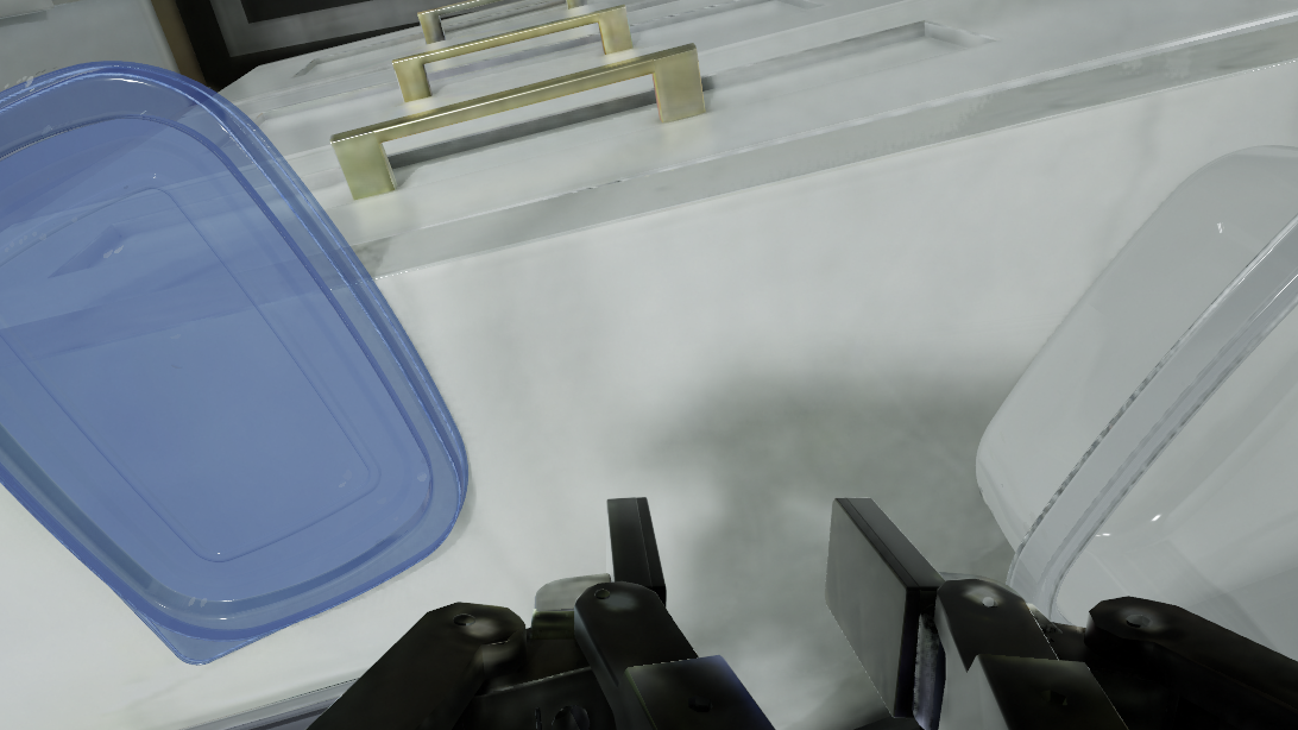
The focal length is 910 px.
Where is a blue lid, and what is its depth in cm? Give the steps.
Pixel: (273, 391)
Endpoints: (3, 484), (332, 221)
Size in the image = √((332 − 3)² + (484 − 221)²) = 421 px
True size ≈ 11.6 cm
Distance from the camera = focal length × true size ÷ size in the image = 910 × 11.6 ÷ 421 = 25.1 cm
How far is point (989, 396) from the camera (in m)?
0.275
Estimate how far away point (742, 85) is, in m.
0.400
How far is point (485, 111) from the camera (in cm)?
36.0
